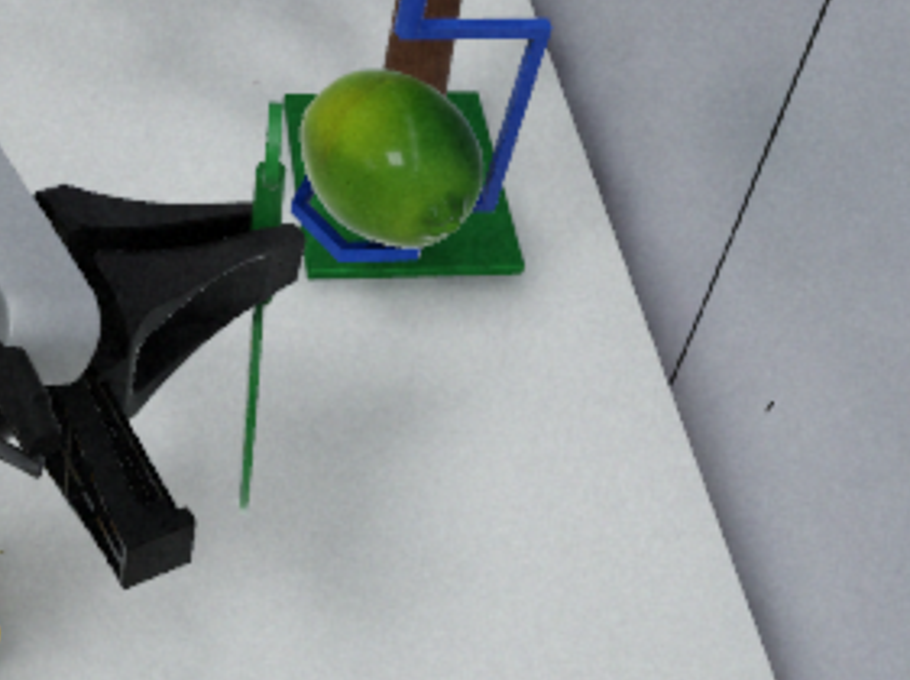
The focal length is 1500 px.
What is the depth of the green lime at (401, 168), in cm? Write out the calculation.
Real size ≈ 7.9 cm
Endpoints: (323, 90), (459, 226)
Size in pixels = √((459 − 323)² + (226 − 90)²) = 192 px
Depth = focal length × real size ÷ size in pixels = 1500 × 7.9 ÷ 192 = 61.7 cm
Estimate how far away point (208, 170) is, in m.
0.79
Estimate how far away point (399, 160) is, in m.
0.59
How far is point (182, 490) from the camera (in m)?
0.65
